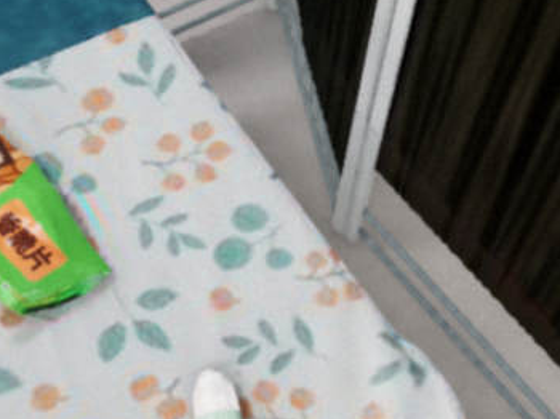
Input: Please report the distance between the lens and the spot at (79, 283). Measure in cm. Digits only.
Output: 94.3
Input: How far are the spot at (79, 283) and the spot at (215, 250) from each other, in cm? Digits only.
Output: 12.2
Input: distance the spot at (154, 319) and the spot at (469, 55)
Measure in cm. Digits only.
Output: 51.1
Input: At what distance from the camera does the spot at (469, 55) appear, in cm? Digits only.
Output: 124.8
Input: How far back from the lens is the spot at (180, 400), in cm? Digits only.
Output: 91.4
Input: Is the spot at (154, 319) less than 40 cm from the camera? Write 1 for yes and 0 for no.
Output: 0
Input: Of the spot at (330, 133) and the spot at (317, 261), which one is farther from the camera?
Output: spot at (330, 133)
